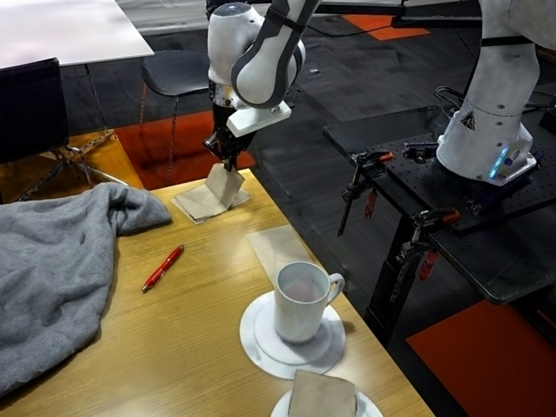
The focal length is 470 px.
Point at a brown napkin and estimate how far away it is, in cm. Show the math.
Location: (213, 192)
Opposite edges: (189, 213), (238, 172)
Apparent size = sqrt((238 - 189)^2 + (213 - 172)^2) = 64 px
Physical size: about 14.4 cm
Depth = focal length * physical size / apparent size = 470 * 14.4 / 64 = 105.8 cm
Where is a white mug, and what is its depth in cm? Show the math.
Location: (296, 279)
Opposite edges: (277, 334), (318, 266)
Apparent size = sqrt((318 - 277)^2 + (334 - 266)^2) = 79 px
Physical size: about 14.0 cm
Depth = focal length * physical size / apparent size = 470 * 14.0 / 79 = 83.3 cm
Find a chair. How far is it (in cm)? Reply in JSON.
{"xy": [161, 71], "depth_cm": 228.2}
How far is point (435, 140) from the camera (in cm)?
114.2
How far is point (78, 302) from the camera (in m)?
0.82
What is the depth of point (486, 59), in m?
0.86
